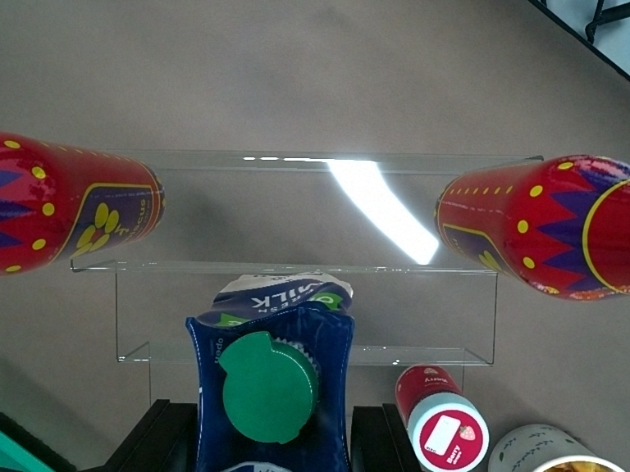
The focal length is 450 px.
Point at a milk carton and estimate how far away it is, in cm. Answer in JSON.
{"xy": [244, 372], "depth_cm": 14.7}
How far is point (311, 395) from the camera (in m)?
0.145
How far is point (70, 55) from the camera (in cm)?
40.7
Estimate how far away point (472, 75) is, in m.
0.405
